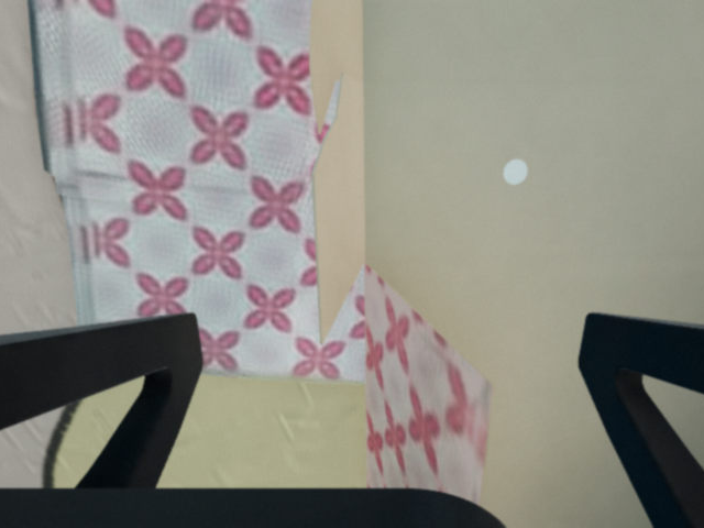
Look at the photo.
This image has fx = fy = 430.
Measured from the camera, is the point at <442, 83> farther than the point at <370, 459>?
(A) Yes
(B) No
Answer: (B) No
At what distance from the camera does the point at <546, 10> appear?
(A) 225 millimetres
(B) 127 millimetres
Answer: (B) 127 millimetres
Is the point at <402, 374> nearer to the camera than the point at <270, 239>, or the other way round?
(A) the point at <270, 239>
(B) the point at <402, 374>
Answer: (B) the point at <402, 374>
